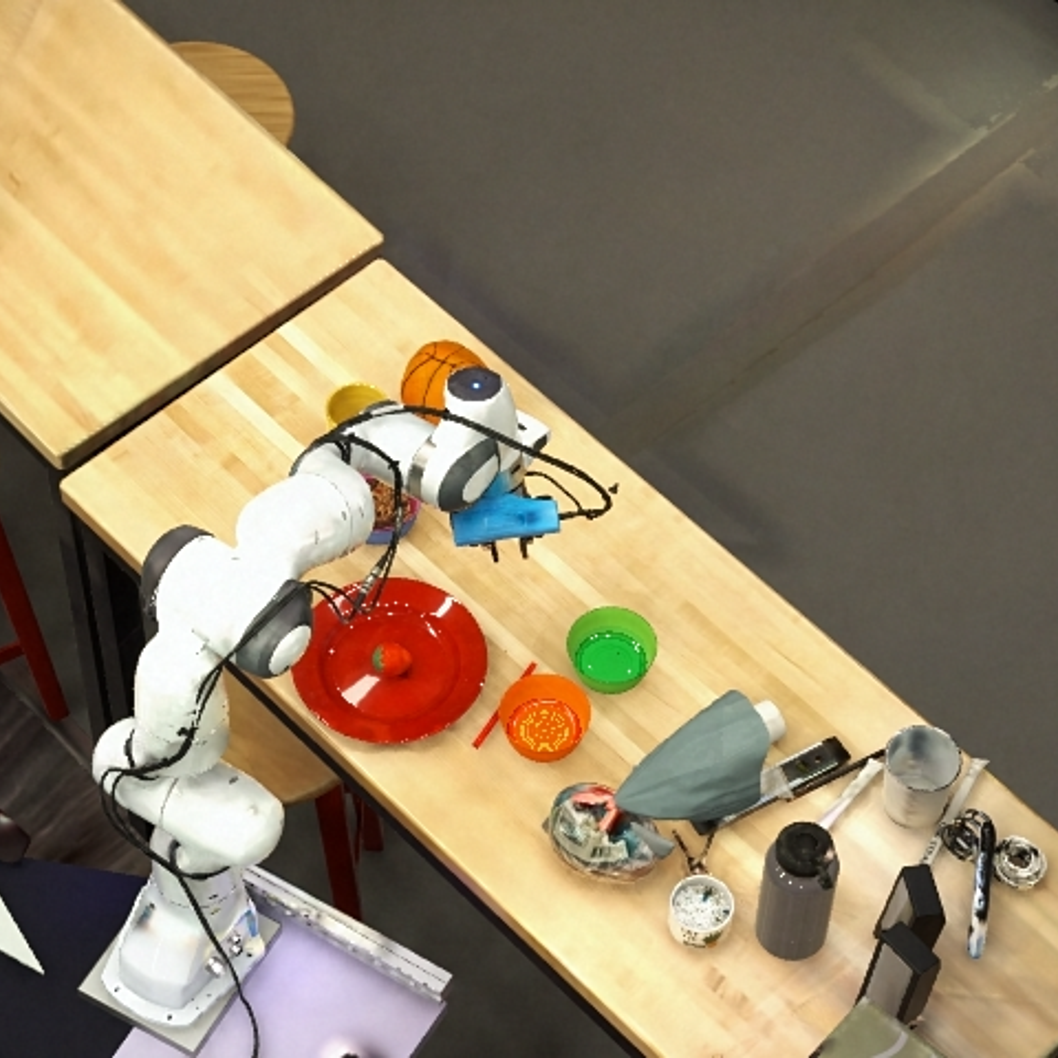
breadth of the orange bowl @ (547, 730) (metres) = 0.1
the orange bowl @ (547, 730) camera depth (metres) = 4.2
